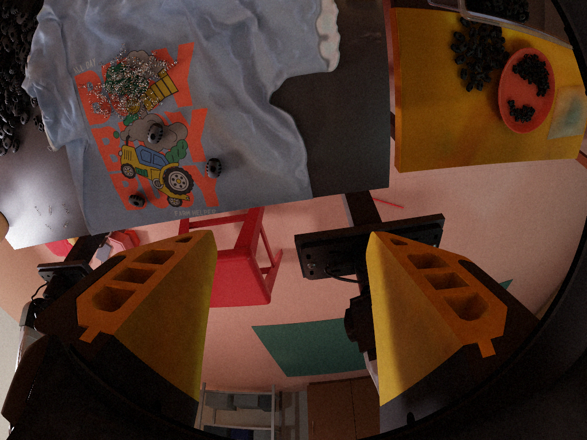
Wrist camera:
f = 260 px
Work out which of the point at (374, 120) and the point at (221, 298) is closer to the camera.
Should be the point at (374, 120).
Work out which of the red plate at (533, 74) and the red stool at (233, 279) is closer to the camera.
Should be the red plate.
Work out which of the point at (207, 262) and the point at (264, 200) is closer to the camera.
Should be the point at (207, 262).
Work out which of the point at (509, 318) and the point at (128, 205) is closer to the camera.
Should be the point at (509, 318).
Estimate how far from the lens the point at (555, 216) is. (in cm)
Roughly 92.3 cm.
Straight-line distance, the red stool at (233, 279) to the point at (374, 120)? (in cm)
Roughly 60.8 cm in a straight line.
